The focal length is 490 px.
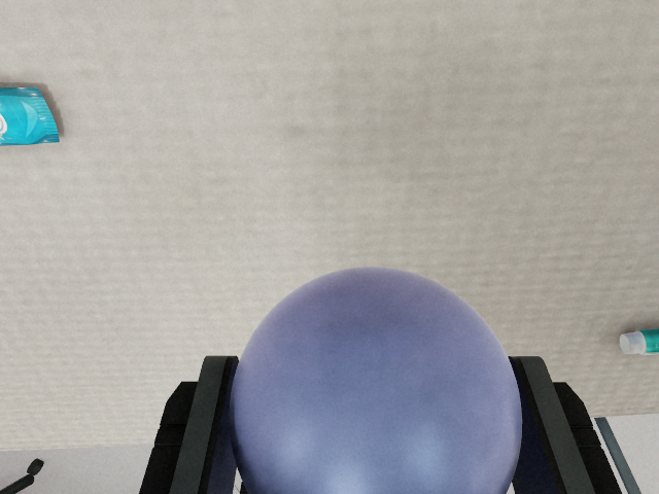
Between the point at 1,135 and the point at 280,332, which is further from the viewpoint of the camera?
the point at 1,135

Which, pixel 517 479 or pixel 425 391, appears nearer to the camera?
pixel 425 391

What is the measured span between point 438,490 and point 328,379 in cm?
2.5

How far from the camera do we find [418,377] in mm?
83

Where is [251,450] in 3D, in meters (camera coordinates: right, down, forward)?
(-0.014, 0.038, 0.090)

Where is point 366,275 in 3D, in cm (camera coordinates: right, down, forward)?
(0.8, 0.6, 10.2)

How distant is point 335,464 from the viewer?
0.080 metres

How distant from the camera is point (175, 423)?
0.332 ft

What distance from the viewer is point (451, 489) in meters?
0.081

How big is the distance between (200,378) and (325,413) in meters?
0.035

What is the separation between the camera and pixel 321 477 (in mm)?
81

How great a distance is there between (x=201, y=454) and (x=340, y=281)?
4.2 cm

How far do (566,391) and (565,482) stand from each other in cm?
2.3

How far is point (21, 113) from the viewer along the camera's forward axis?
0.661 feet

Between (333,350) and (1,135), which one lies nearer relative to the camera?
(333,350)

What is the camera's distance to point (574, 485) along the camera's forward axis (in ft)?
0.284

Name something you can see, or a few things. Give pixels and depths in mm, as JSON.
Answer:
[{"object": "blue sweet", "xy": [30, 117], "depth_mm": 204}]

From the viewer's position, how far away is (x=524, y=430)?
0.331 feet
